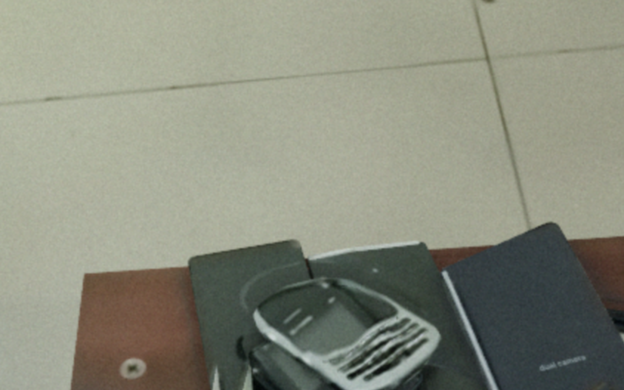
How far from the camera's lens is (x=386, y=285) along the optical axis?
2.013 ft

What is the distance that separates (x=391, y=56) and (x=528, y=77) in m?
0.132

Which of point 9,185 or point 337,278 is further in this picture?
point 9,185

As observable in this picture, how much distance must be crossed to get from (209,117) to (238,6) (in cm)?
18.4

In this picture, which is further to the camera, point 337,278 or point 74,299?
point 74,299

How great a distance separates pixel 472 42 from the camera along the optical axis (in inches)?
41.77

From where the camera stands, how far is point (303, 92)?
3.366 ft

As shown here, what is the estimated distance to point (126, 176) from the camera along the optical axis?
95.9 centimetres

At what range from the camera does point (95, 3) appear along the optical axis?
3.854 feet

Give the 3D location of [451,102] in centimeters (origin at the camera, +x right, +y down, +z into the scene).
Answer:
(12.6, -8.3, 99.5)

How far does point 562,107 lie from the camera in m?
0.976

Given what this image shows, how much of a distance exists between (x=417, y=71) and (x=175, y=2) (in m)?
0.289

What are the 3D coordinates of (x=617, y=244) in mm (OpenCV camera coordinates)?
(180, 29, 649)

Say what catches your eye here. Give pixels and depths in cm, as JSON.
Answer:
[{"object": "phone shell", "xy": [329, 318], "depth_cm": 57.0}]

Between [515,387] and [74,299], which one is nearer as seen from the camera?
[515,387]

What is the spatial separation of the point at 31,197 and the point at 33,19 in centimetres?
28.8

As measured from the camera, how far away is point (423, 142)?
37.69 inches

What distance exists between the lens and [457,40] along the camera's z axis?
106.5 cm
